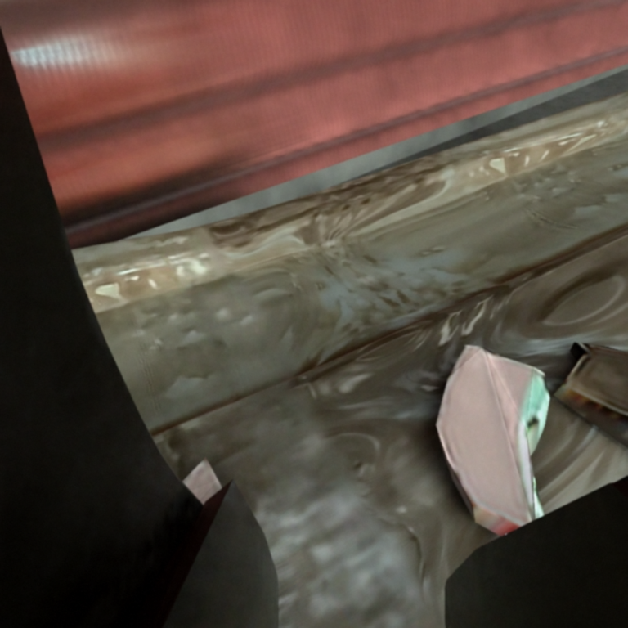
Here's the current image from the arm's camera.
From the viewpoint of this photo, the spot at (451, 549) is 150 millimetres away.
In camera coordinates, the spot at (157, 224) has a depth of 395 millimetres.
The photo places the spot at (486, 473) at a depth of 153 millimetres.
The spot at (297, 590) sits 141 millimetres from the camera.
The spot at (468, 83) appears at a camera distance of 476 millimetres.
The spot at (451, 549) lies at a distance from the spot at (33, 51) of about 333 millimetres.
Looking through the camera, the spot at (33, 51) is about 257 millimetres away.
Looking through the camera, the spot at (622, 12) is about 561 millimetres away.
